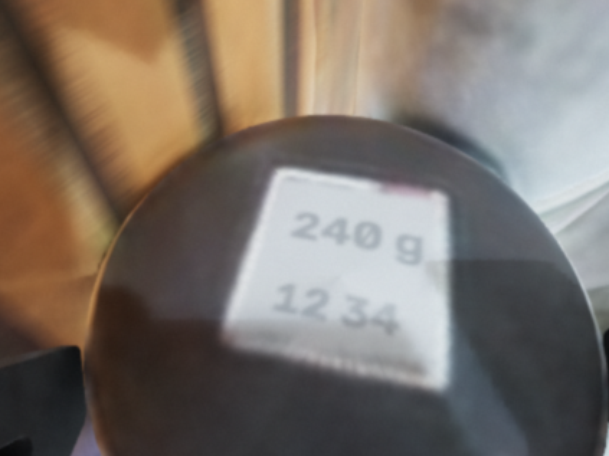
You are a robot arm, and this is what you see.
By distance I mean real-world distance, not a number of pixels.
A straight line from the point at [268, 344] to the point at [428, 206] would be 3.9 cm long.
A straight line from the point at [591, 321] to the point at [375, 138] would be 4.9 cm long.
A straight line from the point at [399, 120] to the point at [513, 345] would be 5.5 cm long.
In camera coordinates, the point at [375, 138] has a depth of 8.9 cm.
The z-distance from the camera to the point at [513, 345] is 6.6 cm.
The point at [399, 120] sits 9.8 cm from the camera.
